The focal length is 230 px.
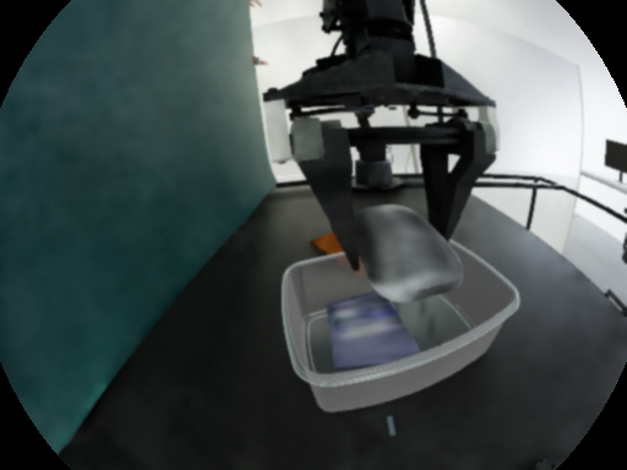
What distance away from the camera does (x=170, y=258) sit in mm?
331

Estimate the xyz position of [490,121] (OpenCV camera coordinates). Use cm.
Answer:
(11.6, -7.5, 10.9)

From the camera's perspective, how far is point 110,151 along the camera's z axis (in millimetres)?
213

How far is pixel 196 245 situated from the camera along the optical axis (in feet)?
1.32

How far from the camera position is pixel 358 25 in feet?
0.30

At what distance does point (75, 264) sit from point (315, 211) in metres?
0.55

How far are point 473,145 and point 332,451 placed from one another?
231mm

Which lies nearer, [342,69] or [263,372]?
[342,69]

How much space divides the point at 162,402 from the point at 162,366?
0.05 metres

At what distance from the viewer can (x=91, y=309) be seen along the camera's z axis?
172 millimetres

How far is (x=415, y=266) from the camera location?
11.8 cm

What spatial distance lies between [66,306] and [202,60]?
1.855 ft

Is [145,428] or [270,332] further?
[270,332]

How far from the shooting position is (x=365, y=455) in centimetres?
11.5

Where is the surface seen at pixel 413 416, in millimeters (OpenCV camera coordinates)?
(82, 149, 138)

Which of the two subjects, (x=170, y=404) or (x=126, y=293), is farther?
(x=126, y=293)

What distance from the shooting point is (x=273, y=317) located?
275mm
